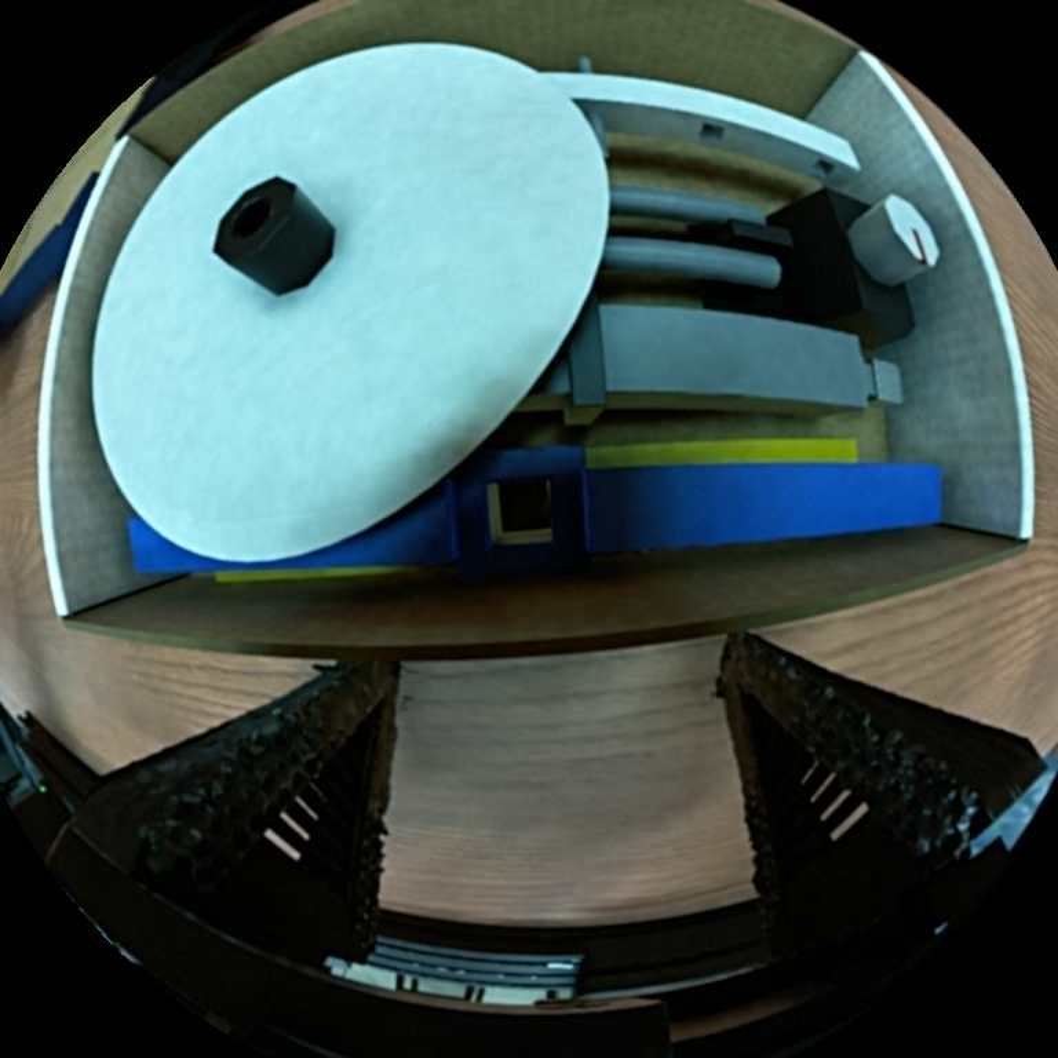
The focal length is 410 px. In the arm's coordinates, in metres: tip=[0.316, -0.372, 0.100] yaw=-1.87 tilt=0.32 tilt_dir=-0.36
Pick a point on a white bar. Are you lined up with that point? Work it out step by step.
White bar: pixel (674, 106)
Where the gripper would land: (561, 636)
Gap right in the picture ~ 0.041 m
Gap up in the picture ~ 0.146 m
Picture right, in the arm's axes = (cos(yaw), sin(yaw)) = (cos(-1.87), sin(-1.87)) = (-0.295, -0.956)
Picture up, in the arm's axes = (-sin(yaw), cos(yaw)) = (0.956, -0.295)
Move = gap right * picture right + gap up * picture up = 0.041 * (-0.295, -0.956) + 0.146 * (0.956, -0.295) = (0.127, -0.082) m
New position = tip + move = (0.316, -0.372) + (0.127, -0.082) = (0.443, -0.454) m
Distance to move = sqrt(0.127**2 + (-0.082)**2) = 0.151 m
Lined up (within 0.02 m)? 0.151 >= 0.02, so no
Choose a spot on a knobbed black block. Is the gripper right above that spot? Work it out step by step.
Knobbed black block: pixel (820, 240)
Where the gripper would land: (561, 636)
Gap right in the picture ~ 0.083 m
Gap up in the picture ~ 0.111 m
Picture right, in the arm's axes = (cos(yaw), sin(yaw)) = (cos(-1.87), sin(-1.87)) = (-0.295, -0.956)
Picture up, in the arm's axes = (-sin(yaw), cos(yaw)) = (0.956, -0.295)
Move = gap right * picture right + gap up * picture up = 0.083 * (-0.295, -0.956) + 0.111 * (0.956, -0.295) = (0.082, -0.112) m
New position = tip + move = (0.316, -0.372) + (0.082, -0.112) = (0.398, -0.484) m
Distance to move = sqrt(0.082**2 + (-0.112)**2) = 0.139 m
Lined up (within 0.02 m)? 0.139 >= 0.02, so no
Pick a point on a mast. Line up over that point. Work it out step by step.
Mast: pixel (597, 347)
Where the gripper would land: (561, 636)
Gap right in the picture ~ 0.010 m
Gap up in the picture ~ 0.070 m
Picture right, in the arm's axes = (cos(yaw), sin(yaw)) = (cos(-1.87), sin(-1.87)) = (-0.295, -0.956)
Picture up, in the arm's axes = (-sin(yaw), cos(yaw)) = (0.956, -0.295)
Move = gap right * picture right + gap up * picture up = 0.010 * (-0.295, -0.956) + 0.070 * (0.956, -0.295) = (0.064, -0.030) m
New position = tip + move = (0.316, -0.372) + (0.064, -0.030) = (0.380, -0.402) m
Distance to move = sqrt(0.064**2 + (-0.030)**2) = 0.071 m
Lined up before moving (within 0.02 m)? 0.071 >= 0.02, so no
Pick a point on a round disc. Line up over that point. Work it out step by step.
Round disc: pixel (389, 291)
Where the gripper would land: (561, 636)
Gap right in the picture ~ -0.029 m
Gap up in the picture ~ 0.083 m
Picture right, in the arm's axes = (cos(yaw), sin(yaw)) = (cos(-1.87), sin(-1.87)) = (-0.295, -0.956)
Picture up, in the arm's axes = (-sin(yaw), cos(yaw)) = (0.956, -0.295)
Move = gap right * picture right + gap up * picture up = -0.029 * (-0.295, -0.956) + 0.083 * (0.956, -0.295) = (0.088, 0.003) m
New position = tip + move = (0.316, -0.372) + (0.088, 0.003) = (0.404, -0.369) m
Distance to move = sqrt(0.088**2 + 0.003**2) = 0.088 m
Lined up before moving (within 0.02 m)? 0.088 >= 0.02, so no
